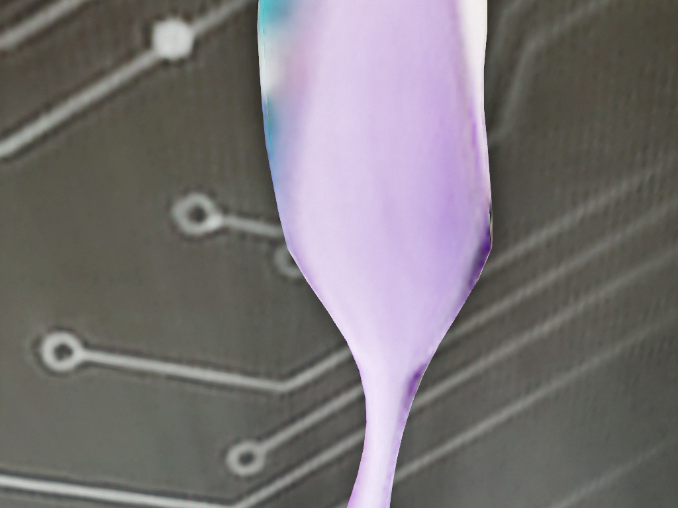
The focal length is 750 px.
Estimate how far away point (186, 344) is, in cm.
7.2
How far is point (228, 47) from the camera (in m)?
0.065
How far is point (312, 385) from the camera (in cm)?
7.5
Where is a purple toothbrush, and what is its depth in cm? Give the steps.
Pixel: (420, 192)
Edges: (291, 254), (491, 249)
Size in pixels = sqrt((491 - 291)^2 + (254 - 249)^2) = 200 px
Actual size: about 1.4 cm
Distance from the camera = focal length * actual size / size in pixels = 750 * 1.4 / 200 = 5.2 cm
